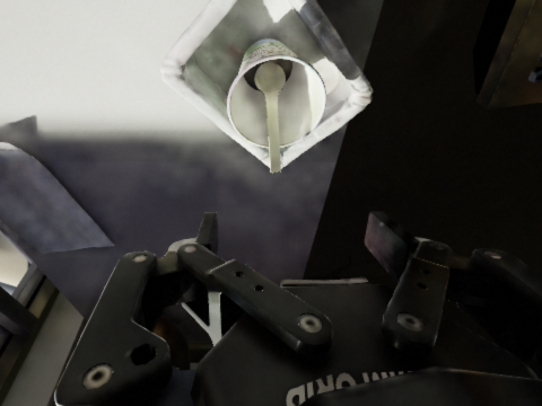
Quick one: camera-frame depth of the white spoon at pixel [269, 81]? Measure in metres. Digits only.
0.326
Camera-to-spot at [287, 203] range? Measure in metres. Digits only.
0.531
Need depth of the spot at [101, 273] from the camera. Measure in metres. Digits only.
0.648
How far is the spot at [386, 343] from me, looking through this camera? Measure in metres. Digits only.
0.075
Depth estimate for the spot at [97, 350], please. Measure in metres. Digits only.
0.063
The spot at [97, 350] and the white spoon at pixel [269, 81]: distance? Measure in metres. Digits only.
0.321
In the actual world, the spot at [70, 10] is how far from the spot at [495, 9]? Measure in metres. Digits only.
0.527
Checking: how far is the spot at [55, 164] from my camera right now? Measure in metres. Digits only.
0.424
